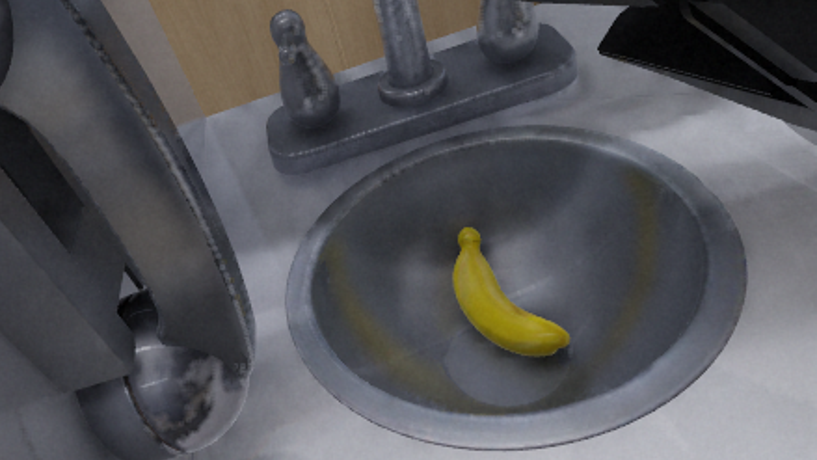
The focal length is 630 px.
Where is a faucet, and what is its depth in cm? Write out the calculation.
Pixel: (464, 97)
Opposite edges: (268, 145), (572, 47)
Size in the image = √((572 − 268)² + (145 − 47)²) = 319 px
Real size ≈ 15.1 cm
Depth = focal length × real size / size in the image = 630 × 15.1 / 319 = 29.8 cm
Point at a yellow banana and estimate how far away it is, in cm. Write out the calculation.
Pixel: (505, 326)
Opposite edges: (457, 258), (543, 355)
Size in the image = √((543 − 457)² + (355 − 258)²) = 130 px
Real size ≈ 5.8 cm
Depth = focal length × real size / size in the image = 630 × 5.8 / 130 = 28.1 cm
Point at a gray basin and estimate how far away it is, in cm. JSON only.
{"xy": [626, 308], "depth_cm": 25.4}
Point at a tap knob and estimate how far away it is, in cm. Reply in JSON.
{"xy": [510, 38], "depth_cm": 28.5}
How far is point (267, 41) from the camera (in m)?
0.807
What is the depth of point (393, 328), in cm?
28.2
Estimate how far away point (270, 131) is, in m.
0.320
